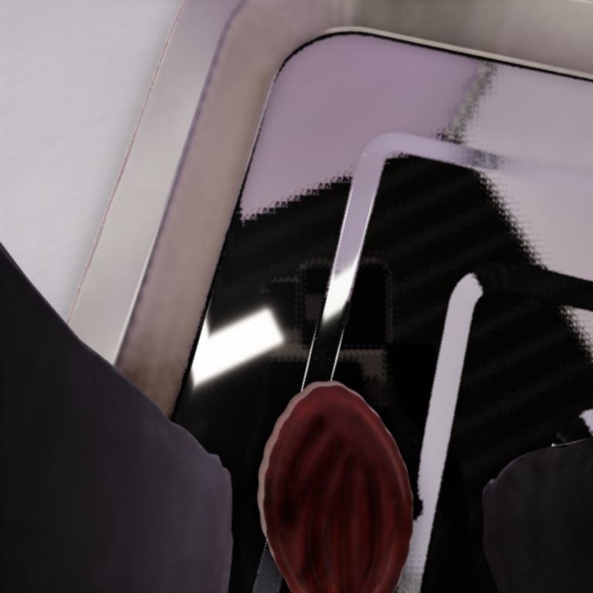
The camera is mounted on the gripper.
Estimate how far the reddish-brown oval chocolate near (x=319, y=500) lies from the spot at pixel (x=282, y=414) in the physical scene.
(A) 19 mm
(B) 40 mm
A
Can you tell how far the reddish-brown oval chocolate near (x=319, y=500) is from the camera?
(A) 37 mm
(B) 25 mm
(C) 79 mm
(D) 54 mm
C
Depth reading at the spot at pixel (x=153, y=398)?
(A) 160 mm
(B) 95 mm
B
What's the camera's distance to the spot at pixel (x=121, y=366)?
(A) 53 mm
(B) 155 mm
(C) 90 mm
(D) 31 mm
C
